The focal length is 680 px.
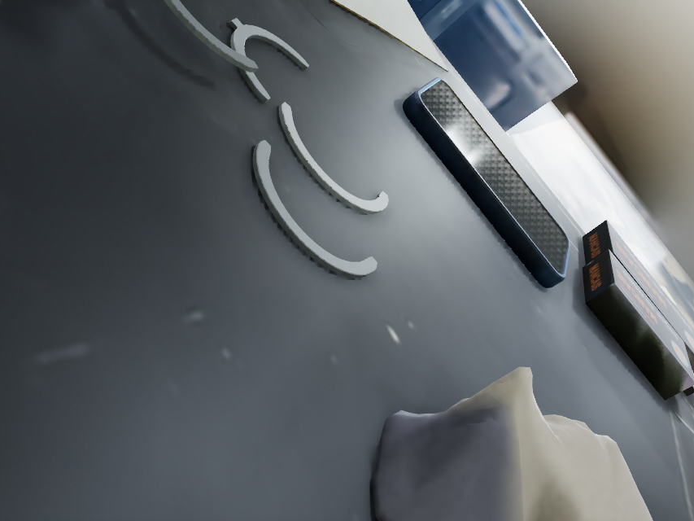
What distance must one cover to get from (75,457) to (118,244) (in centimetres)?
6.5

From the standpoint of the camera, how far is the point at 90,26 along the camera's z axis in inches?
9.20

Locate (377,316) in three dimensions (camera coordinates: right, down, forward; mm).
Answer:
(12, 22, 270)

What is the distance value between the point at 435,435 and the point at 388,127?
22.8 centimetres

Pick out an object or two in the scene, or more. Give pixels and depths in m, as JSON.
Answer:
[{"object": "phone", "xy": [451, 118], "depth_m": 0.465}]

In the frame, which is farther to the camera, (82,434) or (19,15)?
(19,15)

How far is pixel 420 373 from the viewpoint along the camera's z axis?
0.270 metres

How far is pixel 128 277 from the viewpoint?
18.1cm

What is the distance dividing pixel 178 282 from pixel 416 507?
0.098 meters

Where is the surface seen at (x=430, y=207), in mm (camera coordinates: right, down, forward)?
(47, -30, 384)

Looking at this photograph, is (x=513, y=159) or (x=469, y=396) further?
(x=513, y=159)

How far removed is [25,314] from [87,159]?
0.061 meters

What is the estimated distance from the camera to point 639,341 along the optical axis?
48.9 centimetres

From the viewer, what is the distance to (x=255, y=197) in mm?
252

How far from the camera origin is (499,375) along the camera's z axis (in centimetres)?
32.5

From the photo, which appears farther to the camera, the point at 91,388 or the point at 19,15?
the point at 19,15

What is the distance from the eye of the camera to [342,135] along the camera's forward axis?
1.140 feet

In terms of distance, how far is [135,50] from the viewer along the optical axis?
24.6 cm
